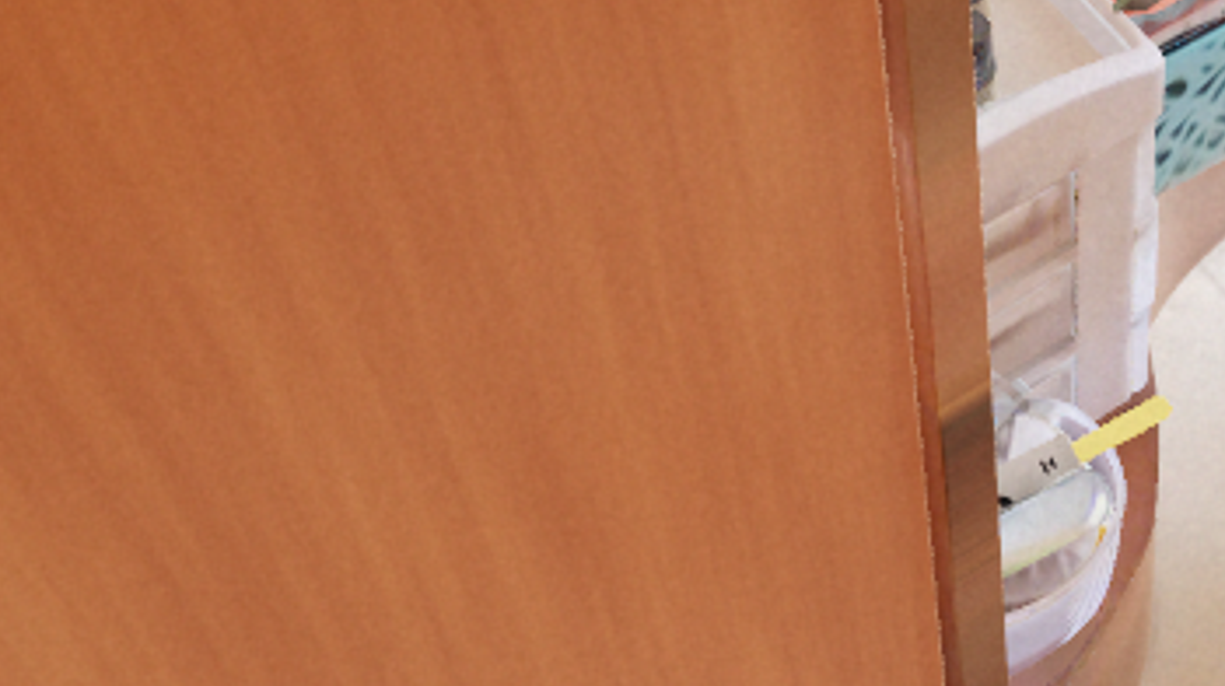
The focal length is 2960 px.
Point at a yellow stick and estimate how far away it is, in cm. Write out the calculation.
Position in the image: (1086, 453)
Edges: (1074, 453), (1168, 403)
Span in pixels = sqrt((1168 - 1074)^2 + (453 - 403)^2) = 106 px
Real span: about 4.7 cm
Distance = focal length * real span / span in pixels = 2960 * 4.7 / 106 = 131.2 cm
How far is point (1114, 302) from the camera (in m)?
1.32
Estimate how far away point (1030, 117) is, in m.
1.16
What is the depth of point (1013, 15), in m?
1.24
